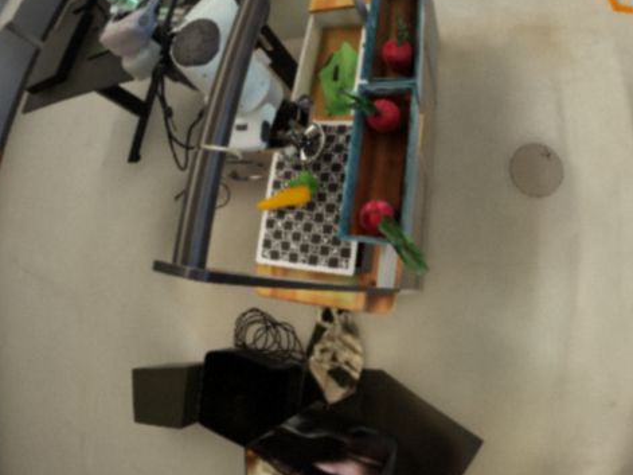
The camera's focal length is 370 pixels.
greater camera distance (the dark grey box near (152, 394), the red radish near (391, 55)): the dark grey box
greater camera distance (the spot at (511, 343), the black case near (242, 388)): the black case near (242, 388)
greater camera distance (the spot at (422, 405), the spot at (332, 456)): the spot at (422, 405)
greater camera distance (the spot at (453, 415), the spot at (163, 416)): the spot at (163, 416)
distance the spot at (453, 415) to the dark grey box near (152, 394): 44 in
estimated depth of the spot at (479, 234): 45 in
